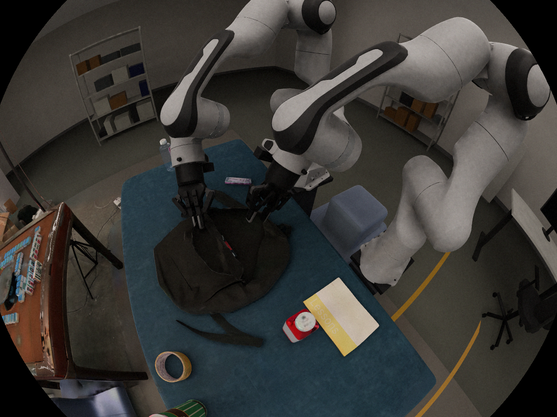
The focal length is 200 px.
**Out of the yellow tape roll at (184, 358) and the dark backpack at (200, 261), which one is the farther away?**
dark backpack

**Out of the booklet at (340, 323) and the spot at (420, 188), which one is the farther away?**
booklet at (340, 323)

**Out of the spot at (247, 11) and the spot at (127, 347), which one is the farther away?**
spot at (127, 347)

